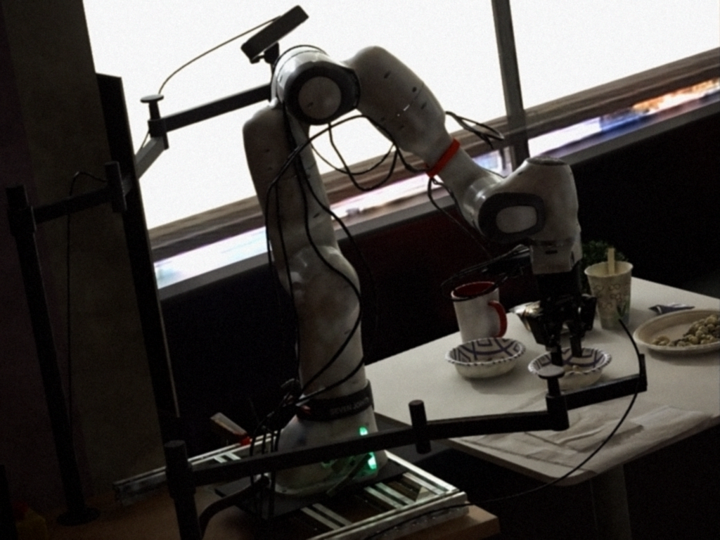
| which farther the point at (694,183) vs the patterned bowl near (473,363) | The point at (694,183) |
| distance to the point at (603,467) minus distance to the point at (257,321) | -1.12 m |
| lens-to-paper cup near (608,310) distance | 4.87 m |
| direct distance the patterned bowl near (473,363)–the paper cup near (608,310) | 0.32 m |
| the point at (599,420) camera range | 4.43 m |
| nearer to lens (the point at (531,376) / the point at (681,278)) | The point at (531,376) |
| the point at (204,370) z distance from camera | 5.27 m |
